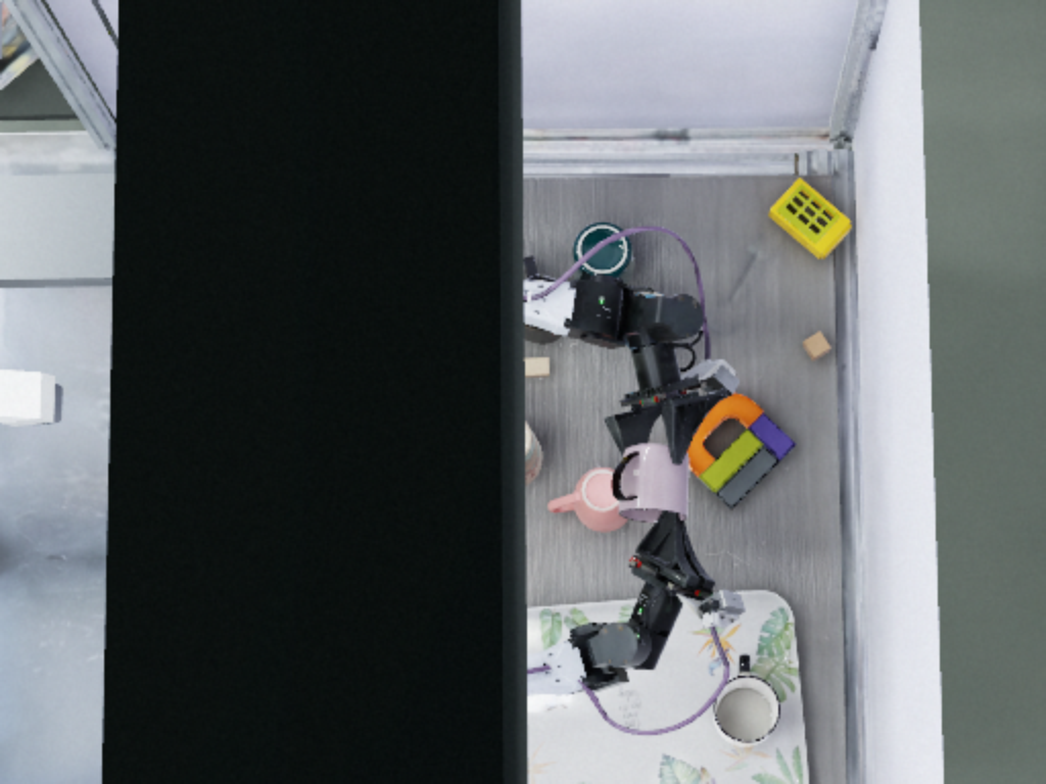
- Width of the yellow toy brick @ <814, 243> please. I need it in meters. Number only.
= 0.07
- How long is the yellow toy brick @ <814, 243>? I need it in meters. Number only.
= 0.10
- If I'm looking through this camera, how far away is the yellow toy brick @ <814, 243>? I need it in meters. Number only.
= 4.11
